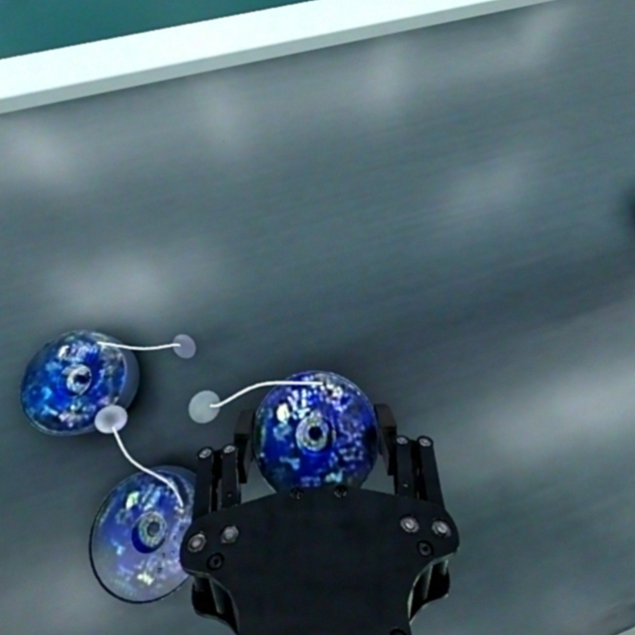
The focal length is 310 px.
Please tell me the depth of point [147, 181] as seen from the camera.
25.9 cm
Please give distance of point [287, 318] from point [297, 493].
13.2 cm
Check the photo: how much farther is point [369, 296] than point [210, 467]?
10.4 cm
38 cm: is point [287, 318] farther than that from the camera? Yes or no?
no
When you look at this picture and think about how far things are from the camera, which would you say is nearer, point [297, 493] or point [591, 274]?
point [297, 493]
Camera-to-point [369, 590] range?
8.6 cm
